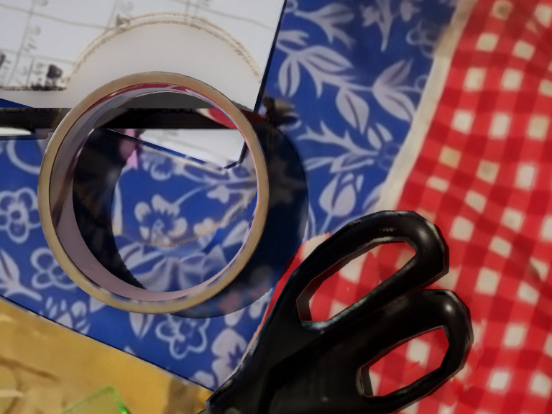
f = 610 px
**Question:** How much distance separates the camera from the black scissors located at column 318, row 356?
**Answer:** The depth is 24.1cm.

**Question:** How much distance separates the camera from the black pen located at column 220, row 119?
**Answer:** The depth is 26.1cm.

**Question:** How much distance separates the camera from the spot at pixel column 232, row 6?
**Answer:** The depth is 28.0cm.

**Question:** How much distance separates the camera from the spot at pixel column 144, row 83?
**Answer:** The depth is 23.8cm.

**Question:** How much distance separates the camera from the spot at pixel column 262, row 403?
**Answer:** The depth is 23.5cm.

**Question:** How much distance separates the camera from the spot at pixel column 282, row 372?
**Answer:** The depth is 23.8cm.

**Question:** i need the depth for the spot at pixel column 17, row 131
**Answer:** Roughly 25.8cm.

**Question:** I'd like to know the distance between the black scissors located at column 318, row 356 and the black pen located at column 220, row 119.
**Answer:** Straight line: 10.7cm.

